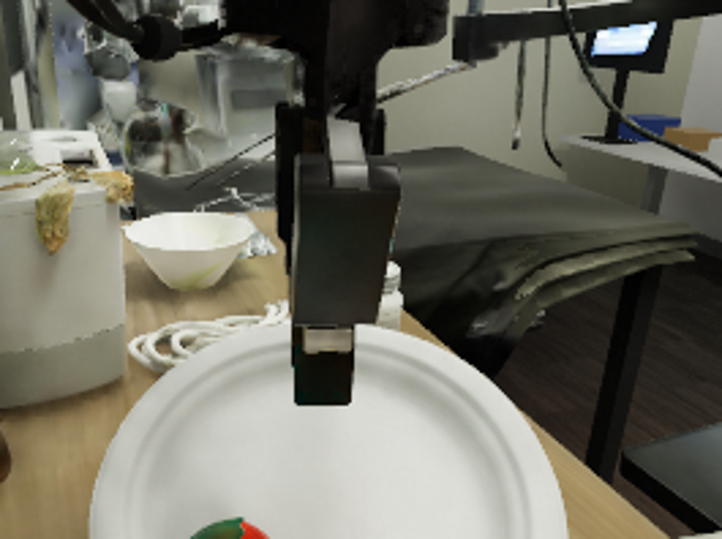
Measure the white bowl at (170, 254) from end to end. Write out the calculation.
Physical span: about 9.2 cm
Endpoints: (138, 251), (239, 251)
Span in the image = 239 - 138 = 101 px
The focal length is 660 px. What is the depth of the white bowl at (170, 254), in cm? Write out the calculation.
Distance = focal length * physical span / span in the image = 660 * 9.2 / 101 = 60.1 cm
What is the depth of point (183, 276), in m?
0.621
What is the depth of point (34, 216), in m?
0.396
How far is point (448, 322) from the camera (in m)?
1.099
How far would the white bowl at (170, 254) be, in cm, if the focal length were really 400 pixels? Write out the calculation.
Distance = focal length * physical span / span in the image = 400 * 9.2 / 101 = 36.4 cm
